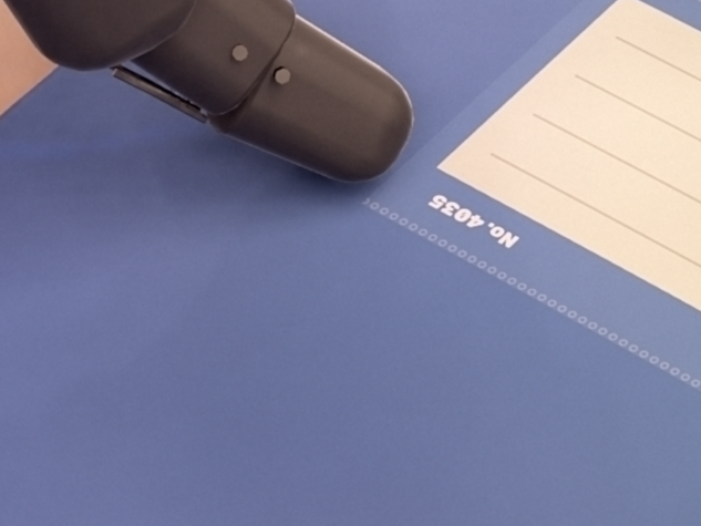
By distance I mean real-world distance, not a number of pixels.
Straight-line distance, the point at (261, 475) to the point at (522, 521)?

4.2 cm

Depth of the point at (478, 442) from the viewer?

70.0 cm

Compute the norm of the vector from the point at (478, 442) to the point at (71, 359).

6.9 cm

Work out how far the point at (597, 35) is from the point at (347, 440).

10.0 cm

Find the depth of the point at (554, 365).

71.1 cm

